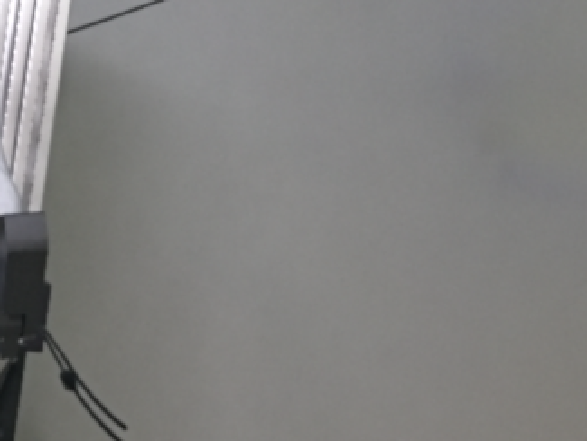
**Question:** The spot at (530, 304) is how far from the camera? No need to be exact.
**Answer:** 7 ft

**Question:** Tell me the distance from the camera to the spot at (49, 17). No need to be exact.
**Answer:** 3 ft

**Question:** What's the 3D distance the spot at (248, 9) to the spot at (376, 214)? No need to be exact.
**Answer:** 2 ft

